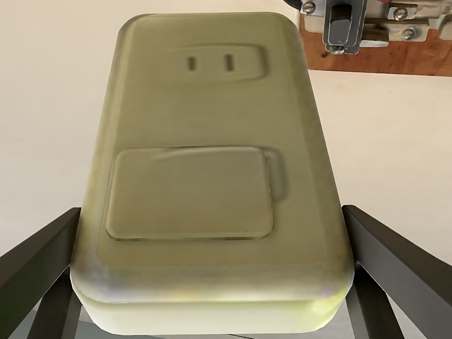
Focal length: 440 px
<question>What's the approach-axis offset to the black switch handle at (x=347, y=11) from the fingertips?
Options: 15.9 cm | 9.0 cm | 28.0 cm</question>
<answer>9.0 cm</answer>
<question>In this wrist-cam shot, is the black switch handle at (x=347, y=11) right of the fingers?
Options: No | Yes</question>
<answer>Yes</answer>
